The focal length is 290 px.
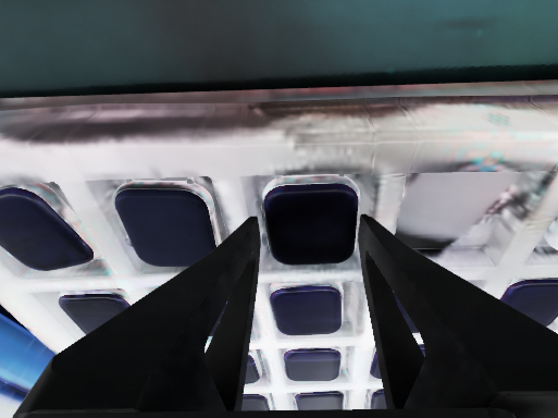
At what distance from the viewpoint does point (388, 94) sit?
4.76 inches

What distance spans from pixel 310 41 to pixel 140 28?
0.070 m

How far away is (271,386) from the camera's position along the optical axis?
208 millimetres

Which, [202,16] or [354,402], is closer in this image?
[202,16]

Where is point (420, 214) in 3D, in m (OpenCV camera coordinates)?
(0.060, 0.002, 0.116)

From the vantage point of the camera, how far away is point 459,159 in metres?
0.086

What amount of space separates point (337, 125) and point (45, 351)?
0.276 m

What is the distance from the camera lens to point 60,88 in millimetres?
139

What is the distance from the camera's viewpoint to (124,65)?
0.130 metres

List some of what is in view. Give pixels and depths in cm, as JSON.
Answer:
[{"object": "dark watch", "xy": [315, 217], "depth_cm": 11.0}]

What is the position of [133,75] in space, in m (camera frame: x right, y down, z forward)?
(-0.065, -0.061, 0.133)

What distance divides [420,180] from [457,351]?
7.2 centimetres

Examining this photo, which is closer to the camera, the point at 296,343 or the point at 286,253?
the point at 286,253

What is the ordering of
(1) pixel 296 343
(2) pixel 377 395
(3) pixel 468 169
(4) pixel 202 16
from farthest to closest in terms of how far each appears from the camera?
(2) pixel 377 395, (1) pixel 296 343, (4) pixel 202 16, (3) pixel 468 169

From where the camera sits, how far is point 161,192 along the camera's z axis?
0.111m

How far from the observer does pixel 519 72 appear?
0.117 m

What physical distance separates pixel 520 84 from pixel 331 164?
102mm

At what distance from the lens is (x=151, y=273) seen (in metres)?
0.141
